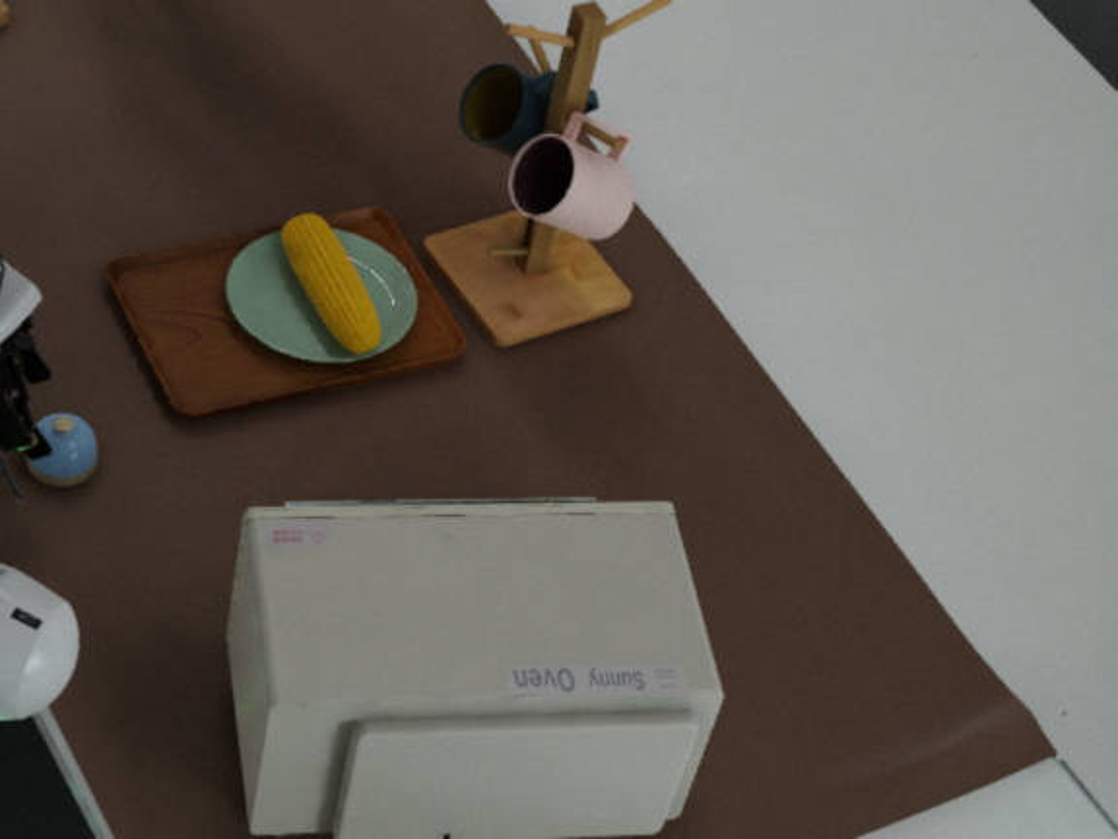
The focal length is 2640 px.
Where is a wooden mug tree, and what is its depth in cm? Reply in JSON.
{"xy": [505, 253], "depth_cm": 259.8}
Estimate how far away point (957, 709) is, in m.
2.33
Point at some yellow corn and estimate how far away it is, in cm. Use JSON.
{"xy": [334, 270], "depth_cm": 252.3}
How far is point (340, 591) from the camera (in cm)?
206.7
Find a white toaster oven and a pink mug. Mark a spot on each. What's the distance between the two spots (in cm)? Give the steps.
White toaster oven: pixel (604, 661), depth ≈ 205.4 cm
Pink mug: pixel (594, 187), depth ≈ 245.6 cm
Gap across the image ≈ 40.4 cm
Depth gap = 245.6 − 205.4 = 40.2 cm
Distance = √(gap across the image² + depth gap²) = √(40.4² + 40.2²) = 57.0 cm
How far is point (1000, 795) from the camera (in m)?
2.28
